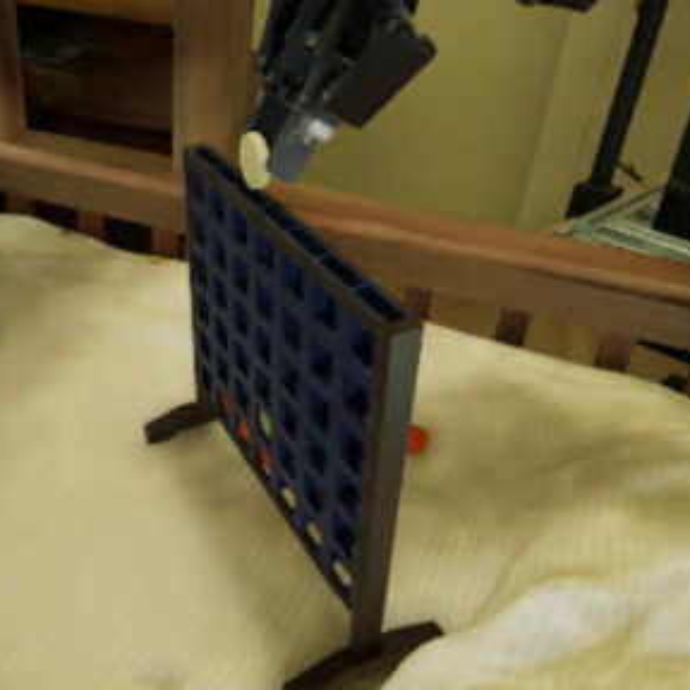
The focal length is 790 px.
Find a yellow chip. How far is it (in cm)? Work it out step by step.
Pixel: (255, 140)
Edge pixels: (251, 132), (257, 188)
Size in pixels = sqrt((257 - 251)**2 + (188 - 132)**2) = 56 px
True size ~ 3.2 cm
Depth = focal length * true size / size in pixels = 790 * 3.2 / 56 = 45.1 cm
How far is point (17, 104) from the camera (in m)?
0.926
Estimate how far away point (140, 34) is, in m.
2.145
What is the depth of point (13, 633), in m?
0.483
